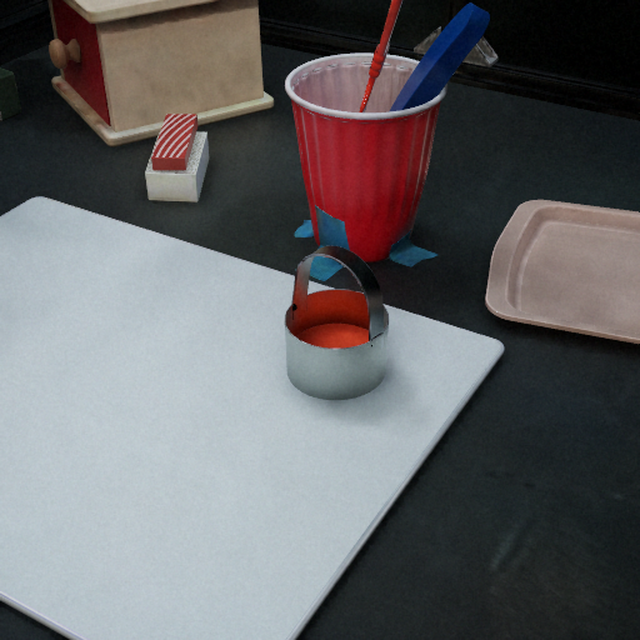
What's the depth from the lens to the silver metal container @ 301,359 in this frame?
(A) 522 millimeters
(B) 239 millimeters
(A) 522 millimeters
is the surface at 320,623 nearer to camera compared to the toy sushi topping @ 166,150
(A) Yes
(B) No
(A) Yes
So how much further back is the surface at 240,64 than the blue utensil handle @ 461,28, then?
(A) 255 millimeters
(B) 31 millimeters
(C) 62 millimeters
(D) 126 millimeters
(A) 255 millimeters
